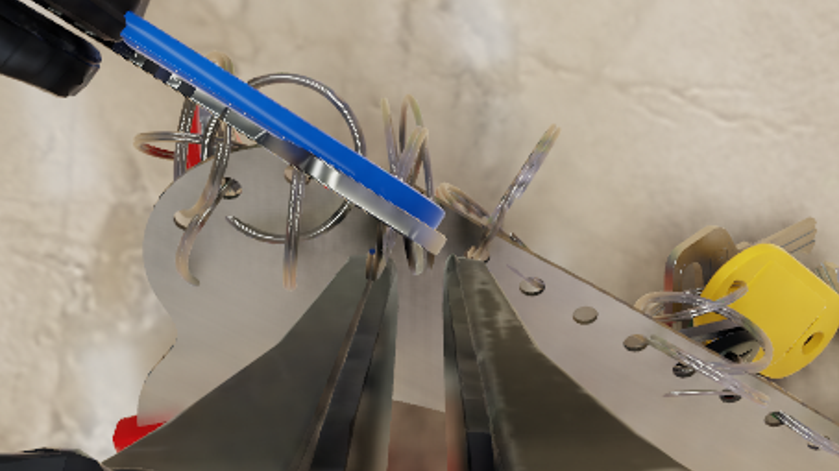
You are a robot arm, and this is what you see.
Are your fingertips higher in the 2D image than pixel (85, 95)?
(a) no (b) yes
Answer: (a)
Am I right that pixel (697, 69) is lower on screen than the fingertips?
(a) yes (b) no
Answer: (b)
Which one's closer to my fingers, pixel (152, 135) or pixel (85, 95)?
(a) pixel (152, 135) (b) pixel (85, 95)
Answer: (a)
